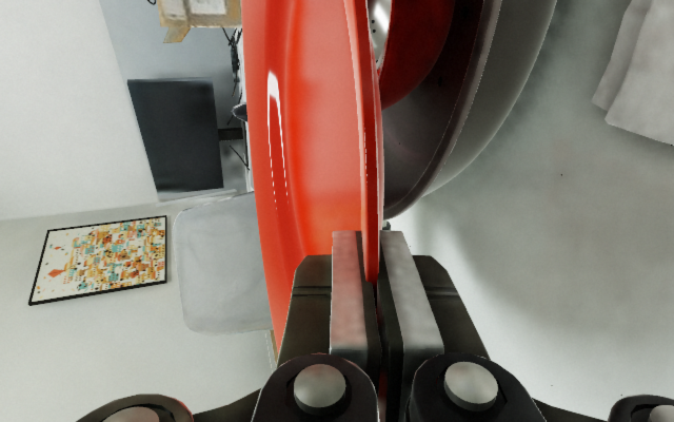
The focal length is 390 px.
camera-to-spot at pixel (600, 84) distance (meters) = 0.14
sensor-to-spot at pixel (236, 237) distance (meters) = 1.51
the spot at pixel (670, 176) or the spot at pixel (577, 8) farther away = spot at pixel (577, 8)
the spot at pixel (286, 214) camera distance (meters) = 0.26
